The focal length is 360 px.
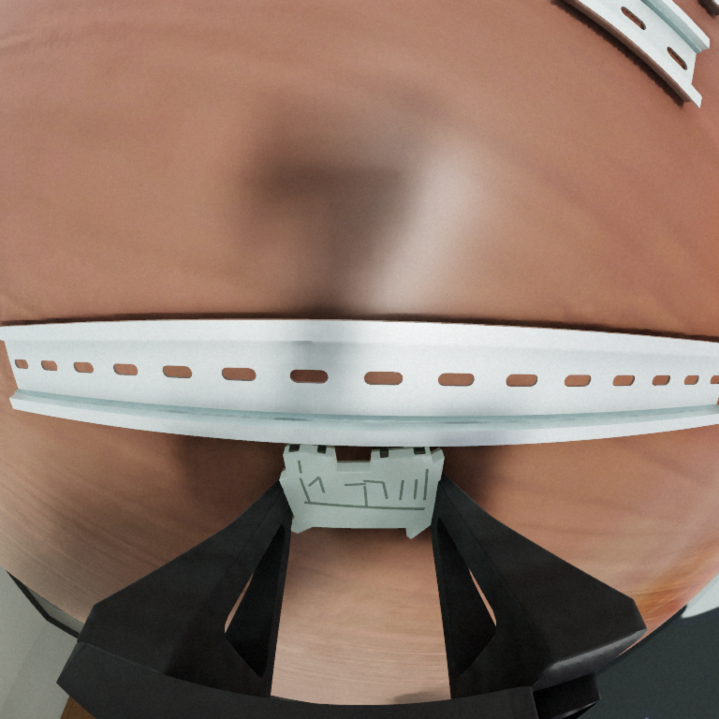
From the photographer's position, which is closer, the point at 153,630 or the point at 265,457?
the point at 153,630

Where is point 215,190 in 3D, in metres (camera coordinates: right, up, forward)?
(-0.035, 0.042, 0.076)

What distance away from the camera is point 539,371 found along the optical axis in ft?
0.304

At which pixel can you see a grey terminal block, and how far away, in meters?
(376, 485), 0.099 meters

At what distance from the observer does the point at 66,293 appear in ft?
0.283

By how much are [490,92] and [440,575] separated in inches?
5.14

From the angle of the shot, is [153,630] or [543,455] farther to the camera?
[543,455]

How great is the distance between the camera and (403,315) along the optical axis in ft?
0.290

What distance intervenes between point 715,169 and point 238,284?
15.9 cm

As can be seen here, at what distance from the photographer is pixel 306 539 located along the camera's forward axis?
0.402 feet

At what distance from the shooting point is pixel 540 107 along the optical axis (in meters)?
0.066

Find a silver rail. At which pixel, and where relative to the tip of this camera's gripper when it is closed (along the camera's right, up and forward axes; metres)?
(546, 354), offset (0.052, 0.044, -0.021)

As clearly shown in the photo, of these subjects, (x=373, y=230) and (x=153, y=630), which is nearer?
(x=153, y=630)

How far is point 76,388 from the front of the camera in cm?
9.8

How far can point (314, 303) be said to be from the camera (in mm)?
88

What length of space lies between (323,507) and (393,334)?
0.059 m

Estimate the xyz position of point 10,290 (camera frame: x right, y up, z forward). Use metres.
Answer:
(-0.129, 0.025, 0.085)

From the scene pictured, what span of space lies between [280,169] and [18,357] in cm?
12.4

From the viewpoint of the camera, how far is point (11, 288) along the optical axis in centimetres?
8.5
